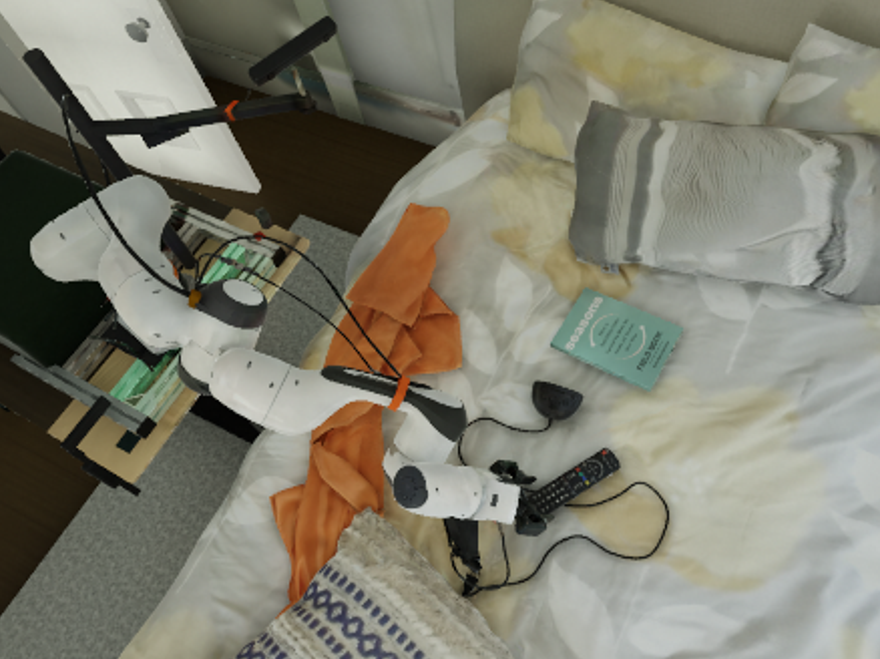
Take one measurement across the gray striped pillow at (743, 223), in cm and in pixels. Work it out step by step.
Actual span ≈ 31.5 cm
Endpoints: (736, 281), (756, 124)
Apparent span = √((756 - 736)² + (281 - 124)²) = 158 px
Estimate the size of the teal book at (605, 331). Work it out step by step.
Actual span ≈ 22.8 cm
Endpoints: (568, 315), (667, 360)
Apparent span = √((667 - 568)² + (360 - 315)²) = 109 px
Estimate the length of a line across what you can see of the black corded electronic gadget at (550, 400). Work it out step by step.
Actual span ≈ 9.8 cm
Endpoints: (530, 394), (577, 409)
Apparent span = √((577 - 530)² + (409 - 394)²) = 49 px
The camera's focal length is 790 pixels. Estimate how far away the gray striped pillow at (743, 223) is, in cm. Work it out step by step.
Distance from the camera = focal length · actual span / apparent span = 790 · 31.5 / 158 = 157.5 cm
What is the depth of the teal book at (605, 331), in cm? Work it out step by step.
Distance from the camera = focal length · actual span / apparent span = 790 · 22.8 / 109 = 165.2 cm
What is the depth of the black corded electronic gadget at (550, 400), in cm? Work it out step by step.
Distance from the camera = focal length · actual span / apparent span = 790 · 9.8 / 49 = 158.0 cm
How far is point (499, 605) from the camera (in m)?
1.431
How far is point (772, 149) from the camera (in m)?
1.556
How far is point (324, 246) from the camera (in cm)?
274.1
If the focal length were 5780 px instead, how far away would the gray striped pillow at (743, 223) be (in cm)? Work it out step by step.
Distance from the camera = focal length · actual span / apparent span = 5780 · 31.5 / 158 = 1152.3 cm
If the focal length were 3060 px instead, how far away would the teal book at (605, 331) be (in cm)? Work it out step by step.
Distance from the camera = focal length · actual span / apparent span = 3060 · 22.8 / 109 = 640.1 cm
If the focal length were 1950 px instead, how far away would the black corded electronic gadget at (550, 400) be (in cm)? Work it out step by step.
Distance from the camera = focal length · actual span / apparent span = 1950 · 9.8 / 49 = 390.0 cm
